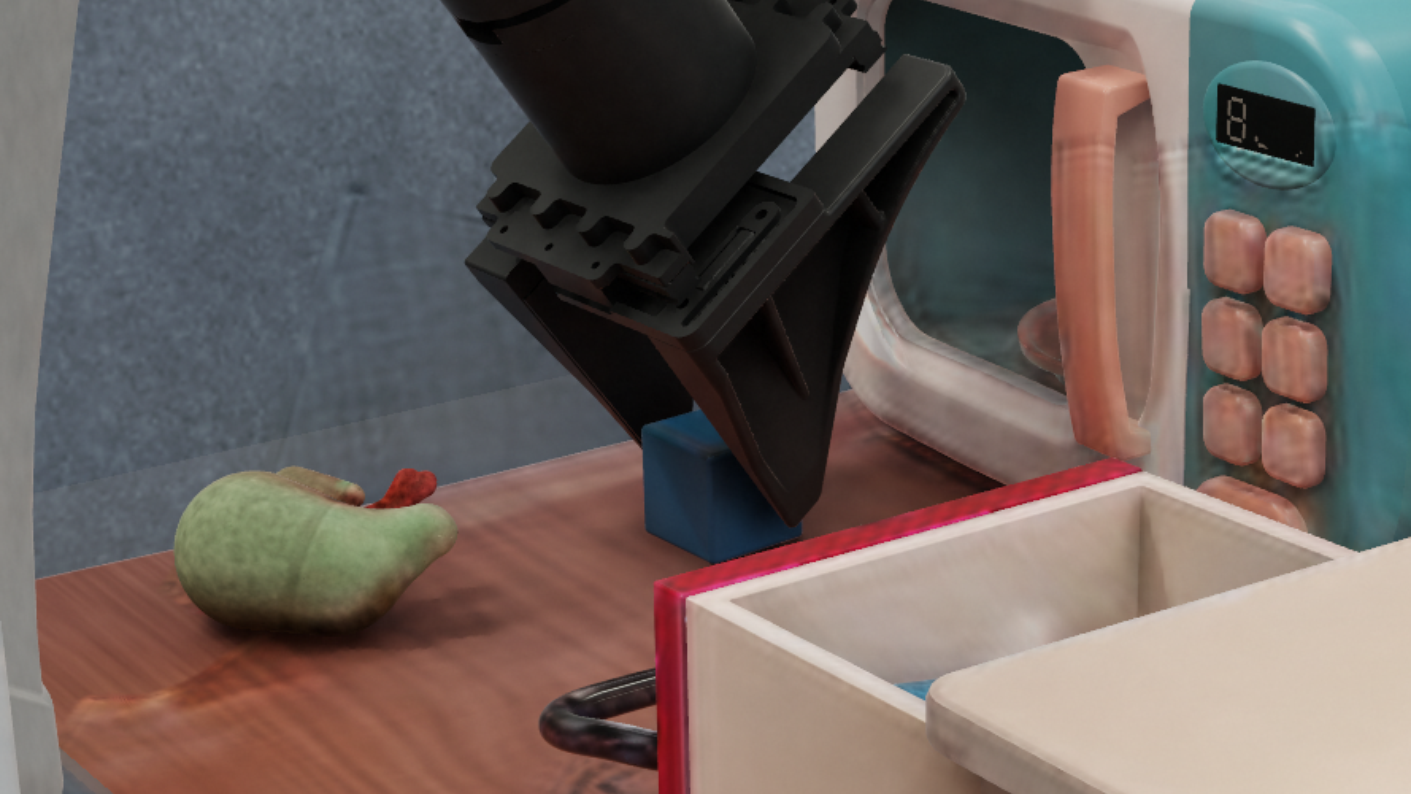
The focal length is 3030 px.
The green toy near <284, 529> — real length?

2.6 inches.

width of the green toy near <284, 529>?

1.7 inches.

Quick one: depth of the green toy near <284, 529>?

29.1 inches.

